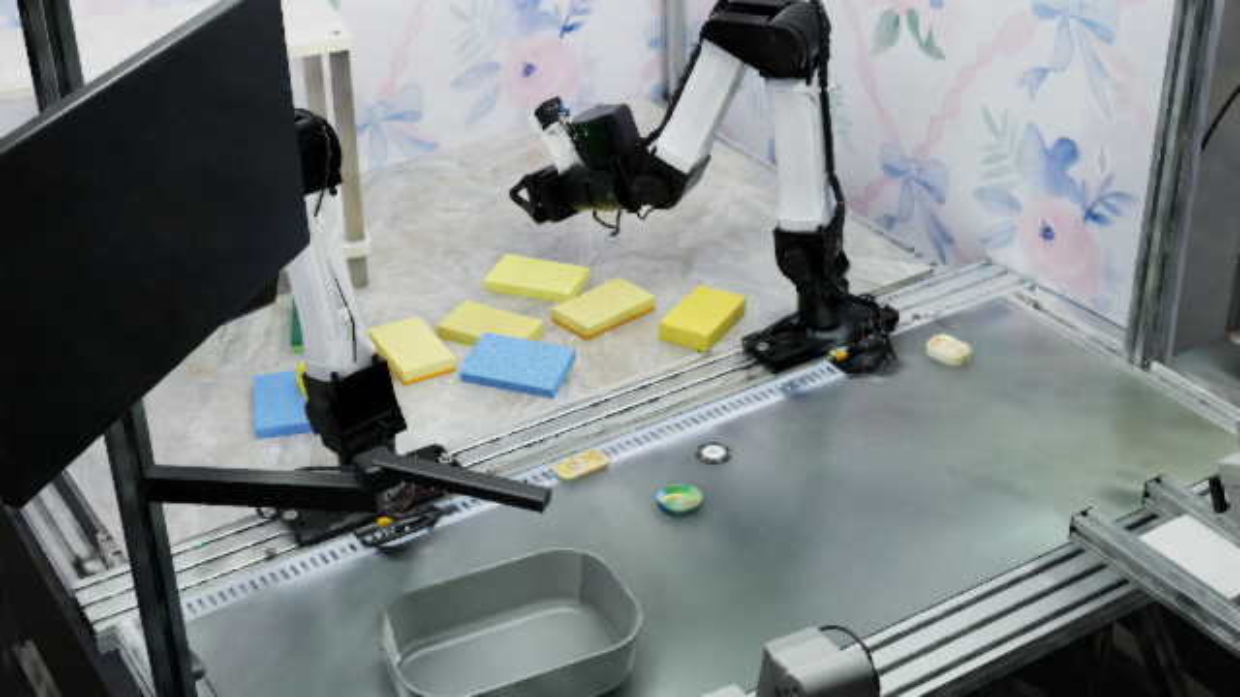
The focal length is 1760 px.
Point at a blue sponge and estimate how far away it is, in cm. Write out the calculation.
Pixel: (485, 368)
Edge pixels: (468, 355), (567, 374)
Size in pixels = √((567 - 468)² + (374 - 355)²) = 101 px
Actual size ≈ 12.4 cm
Depth = focal length × actual size / size in pixels = 1760 × 12.4 / 101 = 216.1 cm
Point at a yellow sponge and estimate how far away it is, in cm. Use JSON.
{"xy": [582, 314], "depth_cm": 218.5}
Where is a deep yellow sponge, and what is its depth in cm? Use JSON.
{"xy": [706, 306], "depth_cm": 218.7}
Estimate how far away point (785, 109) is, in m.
2.008
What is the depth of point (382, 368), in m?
1.829
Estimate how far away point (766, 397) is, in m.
2.053
